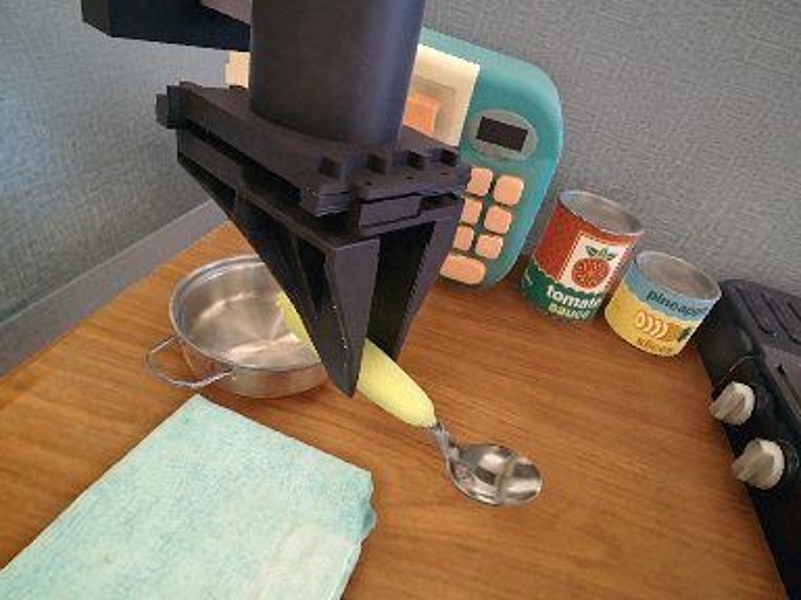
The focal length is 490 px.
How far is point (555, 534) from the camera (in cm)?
23.5
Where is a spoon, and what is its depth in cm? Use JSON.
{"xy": [399, 392], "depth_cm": 20.0}
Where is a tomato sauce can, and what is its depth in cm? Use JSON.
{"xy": [583, 223], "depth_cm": 34.4}
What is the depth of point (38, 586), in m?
0.161
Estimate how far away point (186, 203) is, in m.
0.439
